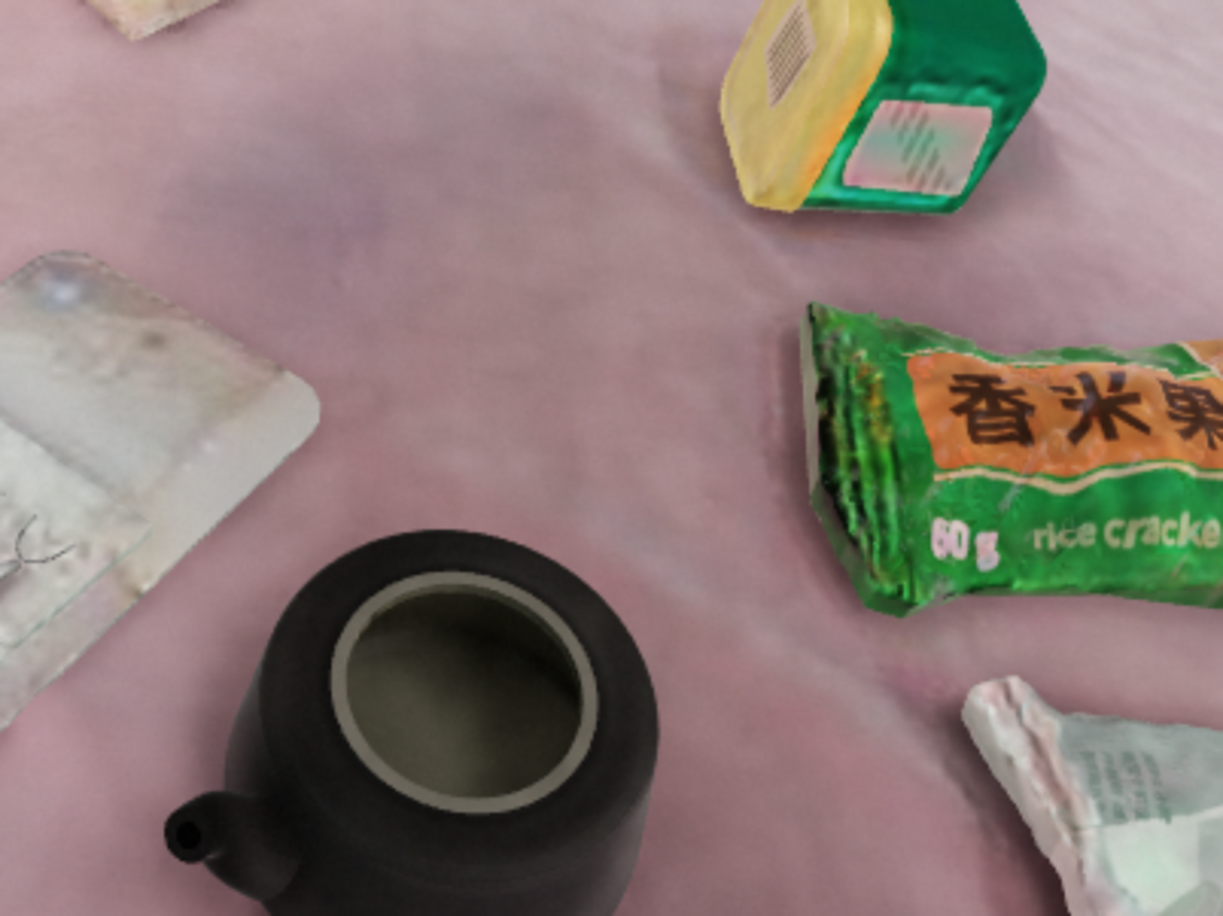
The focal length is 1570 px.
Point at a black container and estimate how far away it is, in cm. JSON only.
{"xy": [442, 731], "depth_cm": 38.7}
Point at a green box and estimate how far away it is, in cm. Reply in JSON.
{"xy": [972, 44], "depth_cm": 50.5}
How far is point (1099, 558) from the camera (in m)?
0.443
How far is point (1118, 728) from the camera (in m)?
0.399
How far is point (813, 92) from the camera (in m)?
0.507
